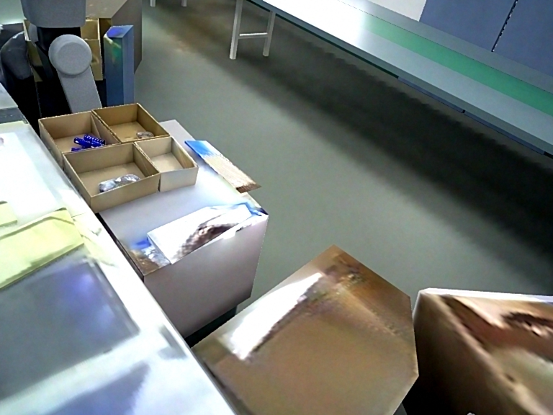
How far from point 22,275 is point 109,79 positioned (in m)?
1.908

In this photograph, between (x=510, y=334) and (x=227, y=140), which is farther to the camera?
(x=227, y=140)

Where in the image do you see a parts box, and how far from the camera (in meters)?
(122,125), 1.530 meters

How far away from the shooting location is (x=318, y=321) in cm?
112.9

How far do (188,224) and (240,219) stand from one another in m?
0.153

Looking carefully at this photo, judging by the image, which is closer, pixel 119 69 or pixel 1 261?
pixel 1 261

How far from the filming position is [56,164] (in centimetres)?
123.5

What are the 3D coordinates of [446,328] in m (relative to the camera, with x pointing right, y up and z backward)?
(0.468, -0.335, -1.232)

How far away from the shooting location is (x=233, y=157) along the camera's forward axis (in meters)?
2.871

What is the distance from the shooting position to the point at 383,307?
1201mm

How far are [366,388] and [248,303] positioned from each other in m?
0.999

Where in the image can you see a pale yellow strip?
(23, 251)

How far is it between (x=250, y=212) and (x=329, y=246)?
3.703 ft

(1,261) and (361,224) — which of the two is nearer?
(1,261)

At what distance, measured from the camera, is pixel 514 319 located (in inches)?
49.50

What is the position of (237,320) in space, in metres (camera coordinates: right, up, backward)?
(-0.095, -0.276, -1.086)

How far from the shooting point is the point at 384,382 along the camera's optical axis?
1018mm

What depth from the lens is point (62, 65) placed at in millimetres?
1583

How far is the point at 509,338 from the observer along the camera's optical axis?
1.202 metres
